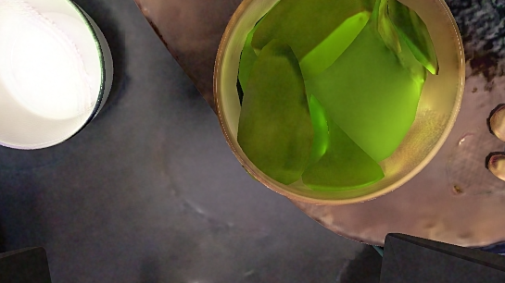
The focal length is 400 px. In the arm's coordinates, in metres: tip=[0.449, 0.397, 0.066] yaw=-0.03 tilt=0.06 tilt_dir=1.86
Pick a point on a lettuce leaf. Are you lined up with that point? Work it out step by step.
Lettuce leaf: pixel (284, 113)
Going straight down, the gripper lands at: (235, 150)
Gap right in the picture ≈ 0.024 m
Gap up in the picture ≈ 0.017 m
Picture right, in the arm's axes = (cos(yaw), sin(yaw)) = (cos(-0.03), sin(-0.03)) = (1.000, -0.030)
Picture up, in the arm's axes = (-sin(yaw), cos(yaw)) = (0.030, 1.000)
Move = gap right * picture right + gap up * picture up = 0.024 * (1.000, -0.030) + 0.017 * (0.030, 1.000) = (0.025, 0.016) m
Target = tip + move = (0.449, 0.397) + (0.025, 0.016) = (0.474, 0.413) m
Length of the move = sqrt(0.025^2 + 0.016^2) = 0.030 m
Lined up (within 0.02 m)? 0.030 >= 0.02, so no
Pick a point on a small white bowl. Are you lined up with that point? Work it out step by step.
Small white bowl: pixel (6, 30)
Going straight down, the gripper lands at: (235, 150)
Gap right in the picture ≈ -0.174 m
Gap up in the picture ≈ 0.062 m
Picture right, in the arm's axes = (cos(yaw), sin(yaw)) = (cos(-0.03), sin(-0.03)) = (1.000, -0.030)
Picture up, in the arm's axes = (-sin(yaw), cos(yaw)) = (0.030, 1.000)
Move = gap right * picture right + gap up * picture up = -0.174 * (1.000, -0.030) + 0.062 * (0.030, 1.000) = (-0.172, 0.067) m
Target = tip + move = (0.449, 0.397) + (-0.172, 0.067) = (0.277, 0.464) m
Length of the move = sqrt((-0.172)^2 + 0.067^2) = 0.185 m
Lined up (within 0.02 m)? 0.185 >= 0.02, so no
